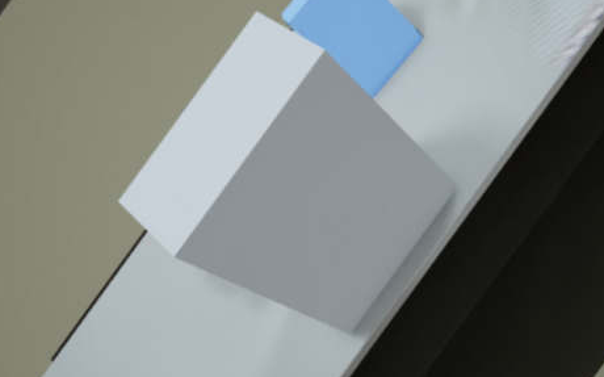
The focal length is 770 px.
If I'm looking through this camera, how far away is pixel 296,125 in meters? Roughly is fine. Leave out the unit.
0.62
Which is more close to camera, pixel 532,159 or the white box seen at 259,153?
white box seen at 259,153
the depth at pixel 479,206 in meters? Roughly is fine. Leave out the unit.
0.95
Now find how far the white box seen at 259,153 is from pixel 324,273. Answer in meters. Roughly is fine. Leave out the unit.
0.19
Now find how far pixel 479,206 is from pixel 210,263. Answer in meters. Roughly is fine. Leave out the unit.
0.43
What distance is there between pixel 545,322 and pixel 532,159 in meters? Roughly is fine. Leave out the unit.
0.56
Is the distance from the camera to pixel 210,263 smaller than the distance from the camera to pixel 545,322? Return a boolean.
true
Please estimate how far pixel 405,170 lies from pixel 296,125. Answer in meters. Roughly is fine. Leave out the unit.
0.17
